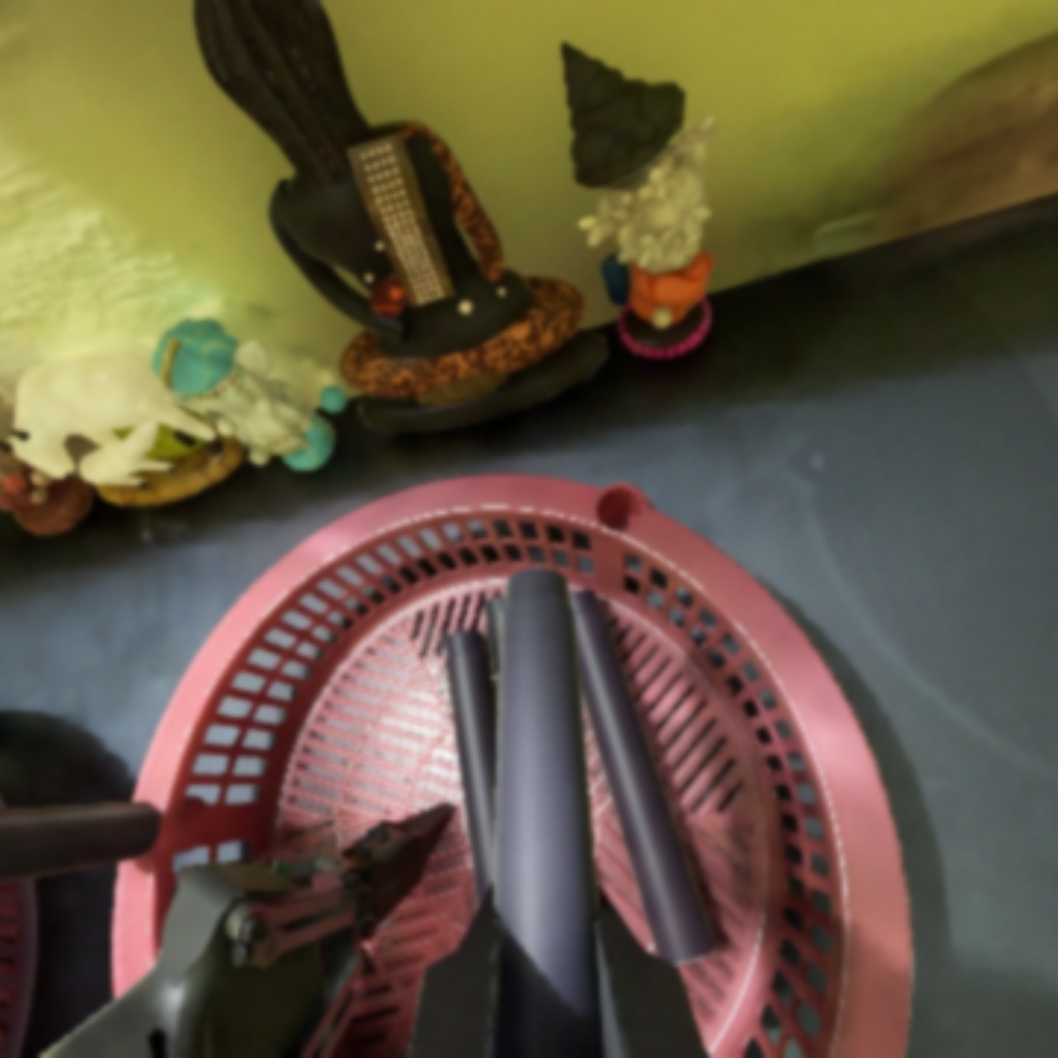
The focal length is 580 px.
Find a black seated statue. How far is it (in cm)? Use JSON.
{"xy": [486, 318], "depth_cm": 31.5}
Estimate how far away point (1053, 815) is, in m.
0.24
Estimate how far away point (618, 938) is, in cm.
11.3
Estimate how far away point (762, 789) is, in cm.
25.5
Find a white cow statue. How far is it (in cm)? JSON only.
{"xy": [171, 451], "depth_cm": 38.4}
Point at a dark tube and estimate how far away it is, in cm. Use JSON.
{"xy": [556, 859], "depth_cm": 12.3}
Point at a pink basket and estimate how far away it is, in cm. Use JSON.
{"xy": [877, 991], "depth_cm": 17.7}
